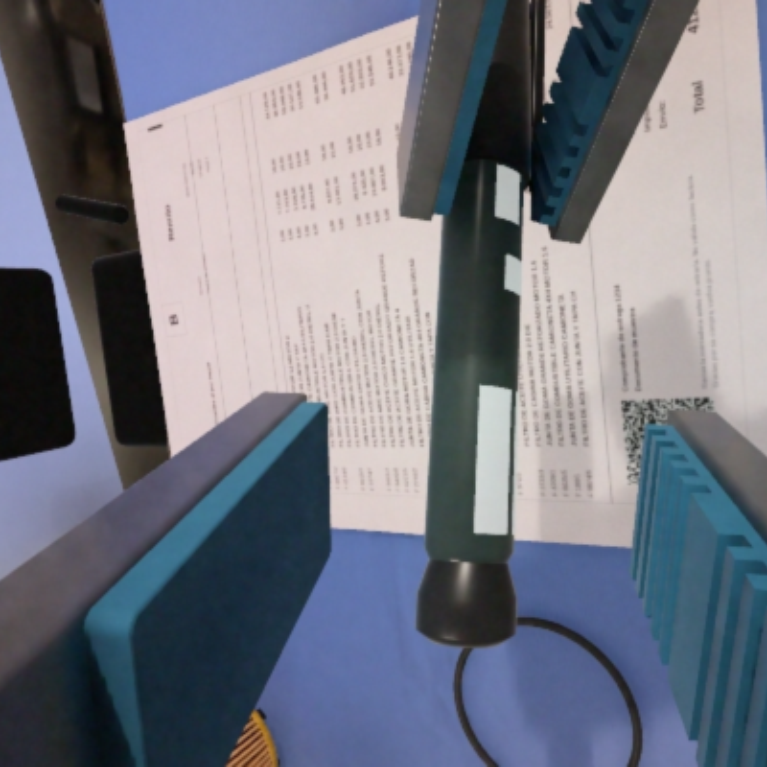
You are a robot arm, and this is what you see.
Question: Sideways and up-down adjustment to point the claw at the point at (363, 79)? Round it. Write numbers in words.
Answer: Left two inches, then up three inches.

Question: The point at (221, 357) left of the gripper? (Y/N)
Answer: Y.

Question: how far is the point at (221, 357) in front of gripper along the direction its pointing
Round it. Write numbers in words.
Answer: Nine inches.

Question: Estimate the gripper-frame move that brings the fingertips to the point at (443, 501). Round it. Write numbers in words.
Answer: Left zero inches, then down one inch, then forward one inch.

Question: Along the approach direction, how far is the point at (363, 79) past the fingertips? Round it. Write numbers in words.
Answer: Eight inches.

